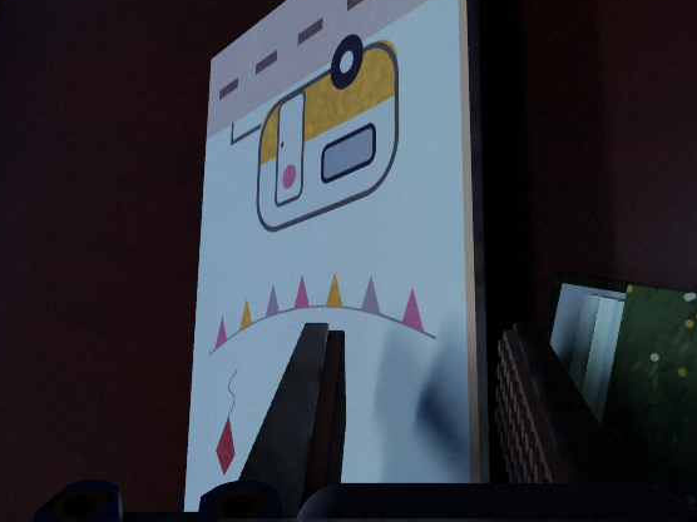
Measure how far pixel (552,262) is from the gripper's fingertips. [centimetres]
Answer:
5.9 cm.
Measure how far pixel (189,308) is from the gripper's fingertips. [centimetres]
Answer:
17.5 cm.
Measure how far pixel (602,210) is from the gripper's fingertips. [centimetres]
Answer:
6.7 cm.
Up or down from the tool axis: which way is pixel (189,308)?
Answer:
Down.
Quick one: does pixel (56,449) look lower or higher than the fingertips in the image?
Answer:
Lower.
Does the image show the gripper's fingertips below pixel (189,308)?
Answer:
Yes.
